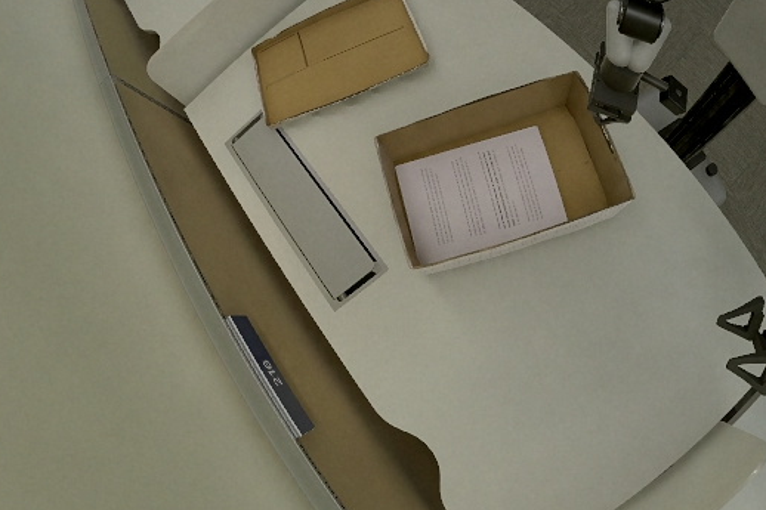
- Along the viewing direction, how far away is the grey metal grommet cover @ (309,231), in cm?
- 90.9 cm.
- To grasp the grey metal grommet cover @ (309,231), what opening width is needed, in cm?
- 10.4 cm.
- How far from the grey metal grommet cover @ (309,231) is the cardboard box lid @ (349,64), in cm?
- 39.3 cm.
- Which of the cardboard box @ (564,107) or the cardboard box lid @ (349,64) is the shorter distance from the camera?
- The cardboard box.
